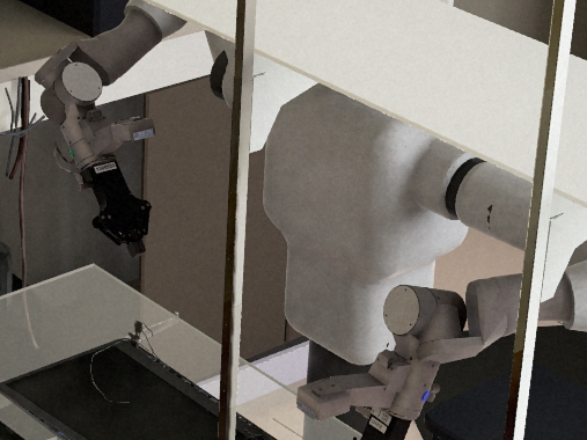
The camera sees the point at (x=554, y=303) at a depth of 2.32 meters.
The depth of the point at (x=567, y=11) is 1.61 meters.
Between the point at (x=366, y=66) and the point at (x=573, y=285), the one closer to the camera is the point at (x=366, y=66).
The point at (x=424, y=198) lies at roughly 2.57 meters from the camera.
The camera sees the point at (x=85, y=53) at a depth of 2.91 meters.
The distance from the camera to the point at (x=362, y=134) is 2.58 meters.
